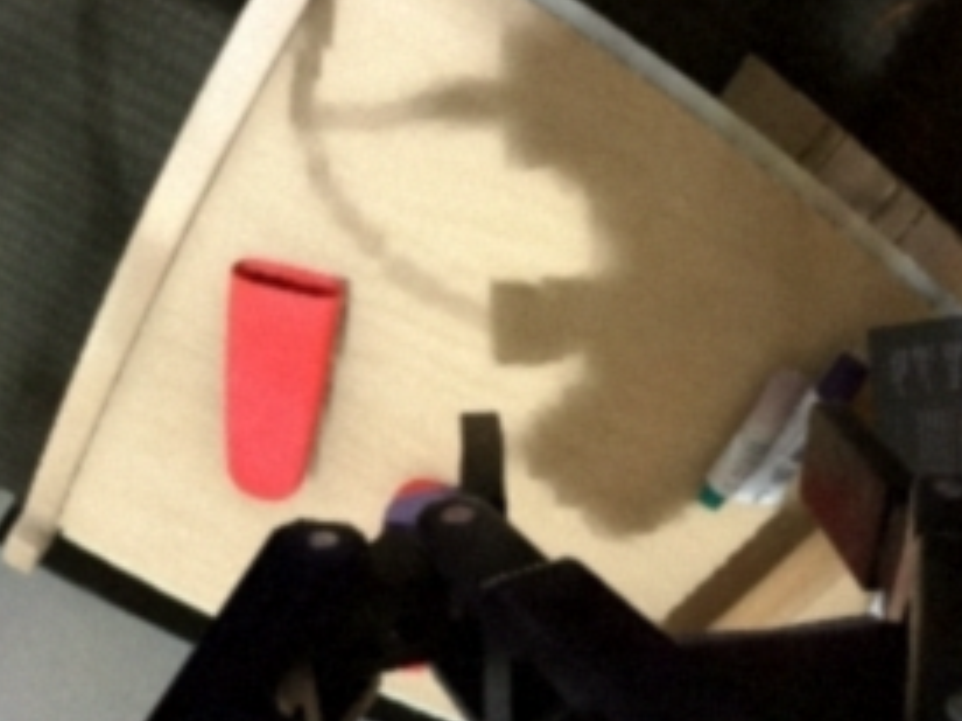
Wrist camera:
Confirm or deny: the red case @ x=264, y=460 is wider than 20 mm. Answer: yes
